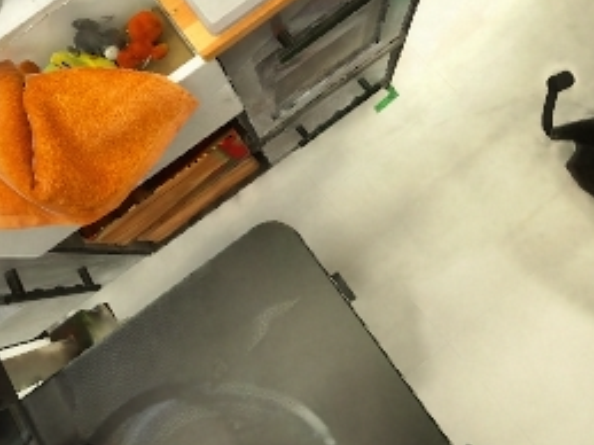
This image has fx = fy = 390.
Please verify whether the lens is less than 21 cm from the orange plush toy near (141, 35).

no

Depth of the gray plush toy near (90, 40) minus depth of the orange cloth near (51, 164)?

The gray plush toy near (90, 40) sits 8.4 cm further back.

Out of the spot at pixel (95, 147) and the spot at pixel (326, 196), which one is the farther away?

The spot at pixel (326, 196) is the more distant one.

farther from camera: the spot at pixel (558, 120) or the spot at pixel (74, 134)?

The spot at pixel (558, 120) is more distant.

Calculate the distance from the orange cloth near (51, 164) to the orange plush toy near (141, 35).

About 19.7 cm.

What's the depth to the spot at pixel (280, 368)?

Its depth is about 19.6 cm.

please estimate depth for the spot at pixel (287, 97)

Somewhere near 61.7 cm.

